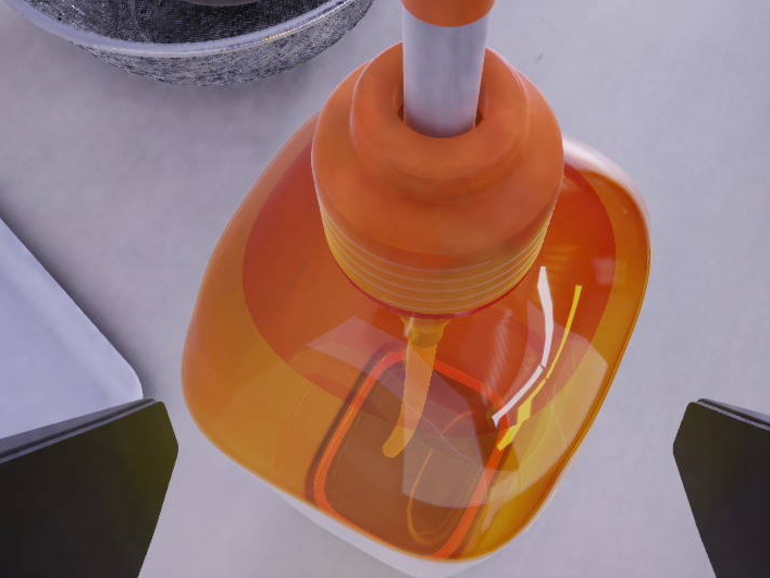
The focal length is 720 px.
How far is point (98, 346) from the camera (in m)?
0.316
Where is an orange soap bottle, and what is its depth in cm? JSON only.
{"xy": [386, 378], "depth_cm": 11.4}
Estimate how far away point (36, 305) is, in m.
0.332
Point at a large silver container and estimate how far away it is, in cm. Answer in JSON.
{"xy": [256, 66], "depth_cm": 33.4}
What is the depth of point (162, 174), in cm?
36.9
